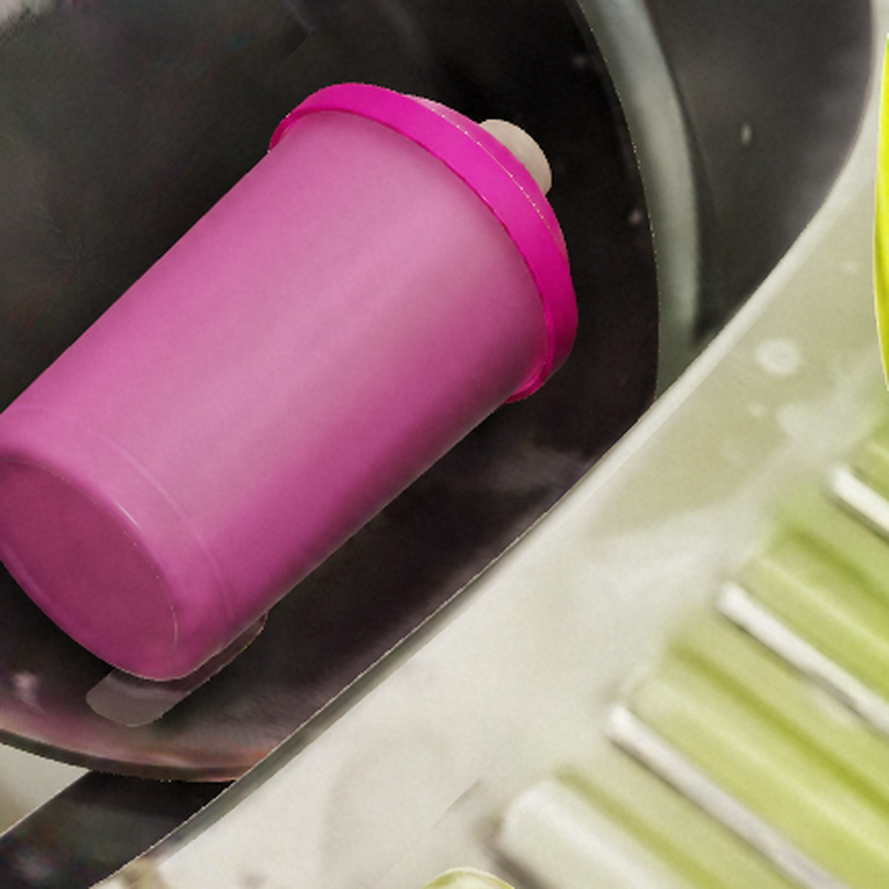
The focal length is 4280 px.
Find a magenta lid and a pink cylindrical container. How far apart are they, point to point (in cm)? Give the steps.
Magenta lid: at (507, 153), depth ≈ 88.4 cm
Pink cylindrical container: at (322, 252), depth ≈ 86.0 cm
Difference in the image plane ≈ 4.5 cm
Depth difference = 88.4 - 86.0 = 2.4 cm
Total distance = √(difference in the image plane² + depth difference²) = √(4.5² + 2.4²) = 5.1 cm
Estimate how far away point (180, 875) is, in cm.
76.8
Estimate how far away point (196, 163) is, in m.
0.935
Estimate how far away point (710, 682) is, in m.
0.789
